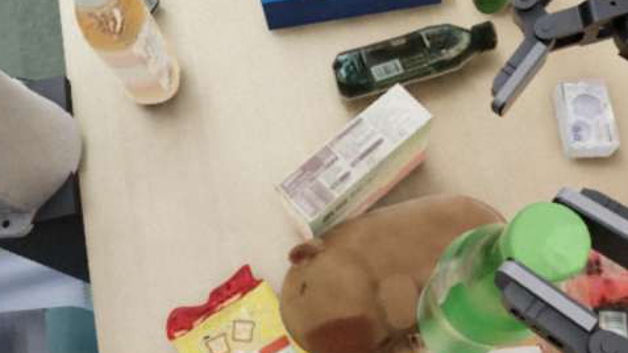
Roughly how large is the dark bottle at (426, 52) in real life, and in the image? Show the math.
True size ≈ 16.2 cm
Edge pixels: (333, 79), (479, 37)
Apparent size = √((479 − 333)² + (79 − 37)²) = 152 px
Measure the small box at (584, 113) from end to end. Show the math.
True size ≈ 8.3 cm
Edge pixels: (578, 80), (593, 156)
Apparent size = √((593 − 578)² + (156 − 80)²) = 77 px
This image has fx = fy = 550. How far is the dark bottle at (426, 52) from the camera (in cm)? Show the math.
Depth = focal length × true size ÷ apparent size = 550 × 16.2 ÷ 152 = 58.6 cm
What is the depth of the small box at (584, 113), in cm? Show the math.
Depth = focal length × true size ÷ apparent size = 550 × 8.3 ÷ 77 = 59.3 cm
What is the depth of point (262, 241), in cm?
57.5
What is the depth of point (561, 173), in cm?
58.3
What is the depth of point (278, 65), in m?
0.637
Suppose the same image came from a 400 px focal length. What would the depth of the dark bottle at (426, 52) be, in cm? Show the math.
Depth = focal length × true size ÷ apparent size = 400 × 16.2 ÷ 152 = 42.6 cm
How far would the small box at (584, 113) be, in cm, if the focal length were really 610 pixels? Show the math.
Depth = focal length × true size ÷ apparent size = 610 × 8.3 ÷ 77 = 65.8 cm
